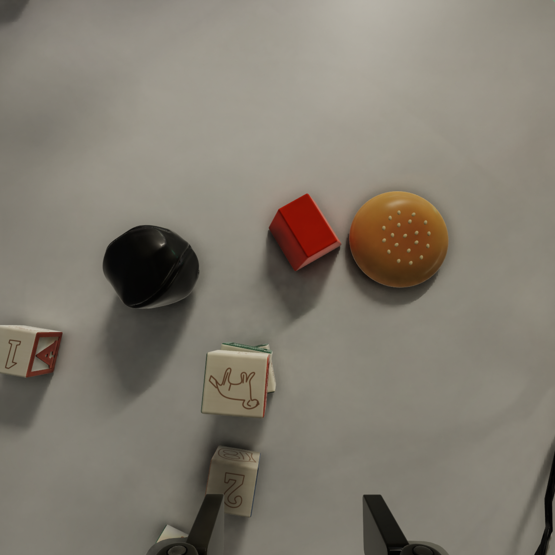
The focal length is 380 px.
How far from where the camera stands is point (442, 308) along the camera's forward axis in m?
0.279

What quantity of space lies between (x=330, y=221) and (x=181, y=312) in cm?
13.2

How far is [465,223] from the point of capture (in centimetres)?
28.8

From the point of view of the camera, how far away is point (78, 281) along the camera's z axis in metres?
0.285

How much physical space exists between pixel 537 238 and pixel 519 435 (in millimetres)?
144

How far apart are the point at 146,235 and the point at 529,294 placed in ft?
0.900

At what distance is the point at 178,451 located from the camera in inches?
10.53

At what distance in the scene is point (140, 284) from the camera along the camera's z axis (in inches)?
9.09

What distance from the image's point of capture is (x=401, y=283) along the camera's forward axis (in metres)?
0.270

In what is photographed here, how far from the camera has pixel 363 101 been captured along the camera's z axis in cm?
30.2

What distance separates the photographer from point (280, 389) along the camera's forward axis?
0.894 ft

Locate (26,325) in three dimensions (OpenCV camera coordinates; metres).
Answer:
(-0.186, 0.036, 0.281)

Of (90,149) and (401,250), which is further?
(90,149)

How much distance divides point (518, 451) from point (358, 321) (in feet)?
0.465

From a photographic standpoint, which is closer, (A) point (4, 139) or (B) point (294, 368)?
(B) point (294, 368)

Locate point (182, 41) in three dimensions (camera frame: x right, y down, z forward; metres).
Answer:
(-0.078, -0.194, 0.312)

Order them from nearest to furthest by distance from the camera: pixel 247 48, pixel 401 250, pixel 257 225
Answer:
pixel 401 250, pixel 257 225, pixel 247 48

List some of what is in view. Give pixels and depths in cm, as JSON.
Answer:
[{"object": "red block", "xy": [300, 230], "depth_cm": 25.5}, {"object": "cube", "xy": [243, 465], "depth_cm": 23.7}]
